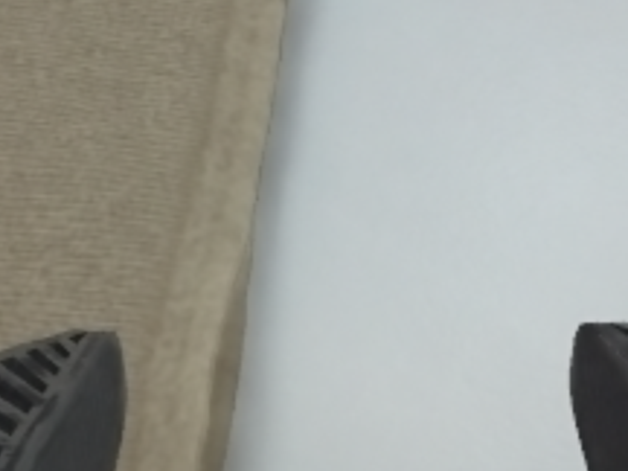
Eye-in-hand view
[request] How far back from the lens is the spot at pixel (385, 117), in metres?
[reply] approximately 0.314 metres
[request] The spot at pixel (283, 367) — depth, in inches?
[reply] approximately 10.9 inches
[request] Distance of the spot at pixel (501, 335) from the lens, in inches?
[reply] approximately 11.1 inches
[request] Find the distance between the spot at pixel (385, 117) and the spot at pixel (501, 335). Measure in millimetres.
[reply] approximately 58 millimetres
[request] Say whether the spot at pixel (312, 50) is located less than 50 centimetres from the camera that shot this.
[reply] yes
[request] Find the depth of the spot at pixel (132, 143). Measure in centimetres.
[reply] approximately 29.6 centimetres
